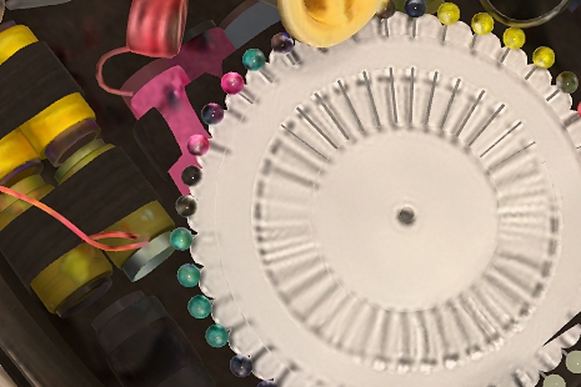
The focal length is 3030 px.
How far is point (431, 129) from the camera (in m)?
0.56
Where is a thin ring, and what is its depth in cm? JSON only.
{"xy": [509, 23], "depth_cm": 57.0}
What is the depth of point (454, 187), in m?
0.55
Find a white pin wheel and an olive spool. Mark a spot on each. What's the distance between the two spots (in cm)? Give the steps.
White pin wheel: at (339, 204), depth: about 54.9 cm
Olive spool: at (66, 275), depth: about 55.3 cm
Offset across the image: about 5.1 cm
Depth offset = 55.3 - 54.9 = 0.4 cm
Straight-line distance = sqrt(offset across the image^2 + depth offset^2) = sqrt(5.1^2 + 0.4^2) = 5.1 cm
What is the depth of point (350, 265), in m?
0.55
